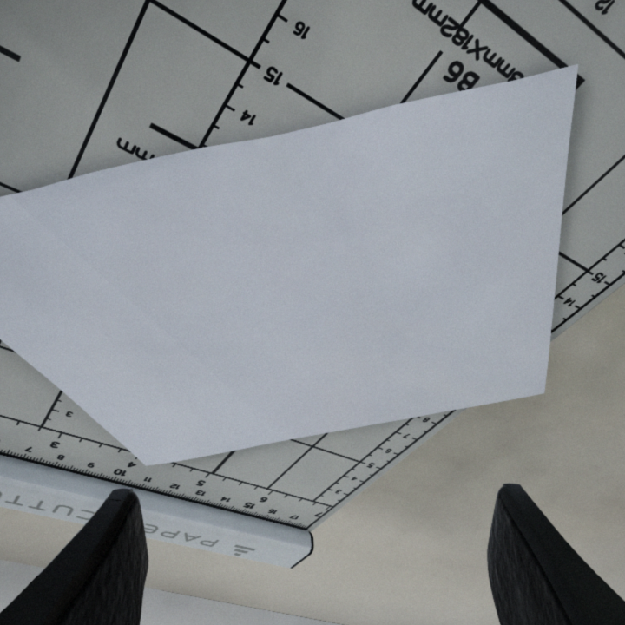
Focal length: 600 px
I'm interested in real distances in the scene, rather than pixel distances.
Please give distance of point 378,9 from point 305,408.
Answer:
Point 378,9 and point 305,408 sit about 11.3 centimetres from each other.
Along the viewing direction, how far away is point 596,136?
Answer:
From the lens, point 596,136 is about 12.7 centimetres away.
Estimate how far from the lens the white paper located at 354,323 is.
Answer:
From the lens, the white paper located at 354,323 is about 15.9 centimetres away.
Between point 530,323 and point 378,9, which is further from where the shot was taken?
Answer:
Depth comparison of point 378,9 and point 530,323: the farther is point 530,323.
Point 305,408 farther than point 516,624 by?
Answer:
The depth of point 305,408 minus the depth of point 516,624 comes out to 6.9 centimetres.
